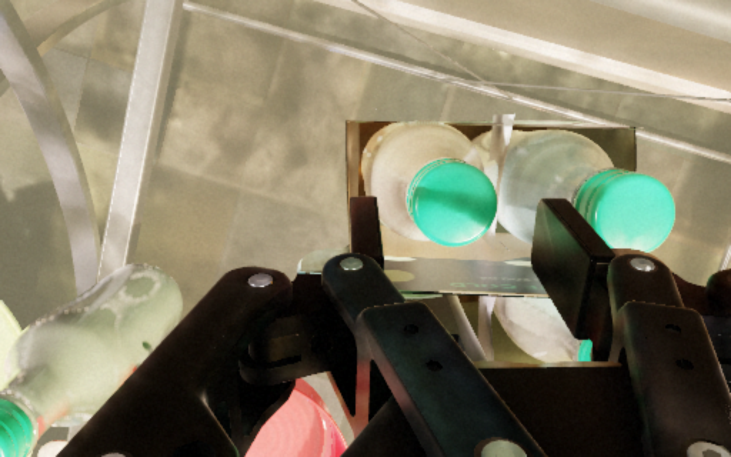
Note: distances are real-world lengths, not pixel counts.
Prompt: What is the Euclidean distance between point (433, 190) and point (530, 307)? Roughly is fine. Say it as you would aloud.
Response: nine centimetres

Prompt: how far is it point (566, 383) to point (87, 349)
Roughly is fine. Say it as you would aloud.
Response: twenty-one centimetres

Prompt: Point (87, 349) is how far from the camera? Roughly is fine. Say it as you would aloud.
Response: twenty-four centimetres

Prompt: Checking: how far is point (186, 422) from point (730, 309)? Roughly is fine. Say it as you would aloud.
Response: ten centimetres

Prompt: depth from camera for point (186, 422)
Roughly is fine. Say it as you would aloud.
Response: eight centimetres

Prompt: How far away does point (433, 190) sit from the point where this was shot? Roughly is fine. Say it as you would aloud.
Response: seventeen centimetres

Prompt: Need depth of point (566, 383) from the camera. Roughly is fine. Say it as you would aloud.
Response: nine centimetres

